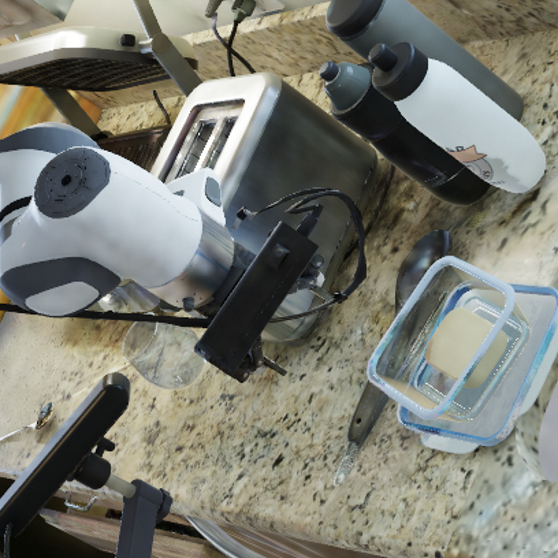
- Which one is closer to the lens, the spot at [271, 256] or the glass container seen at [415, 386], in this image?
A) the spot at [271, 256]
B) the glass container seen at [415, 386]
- A
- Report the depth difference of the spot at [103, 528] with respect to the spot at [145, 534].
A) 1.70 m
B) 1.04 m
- B
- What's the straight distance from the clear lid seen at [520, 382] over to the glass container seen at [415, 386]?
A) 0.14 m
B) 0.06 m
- A
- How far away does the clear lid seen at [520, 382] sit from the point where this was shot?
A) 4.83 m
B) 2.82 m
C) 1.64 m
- C
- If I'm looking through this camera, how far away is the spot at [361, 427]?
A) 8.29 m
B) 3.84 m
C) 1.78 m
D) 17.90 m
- C
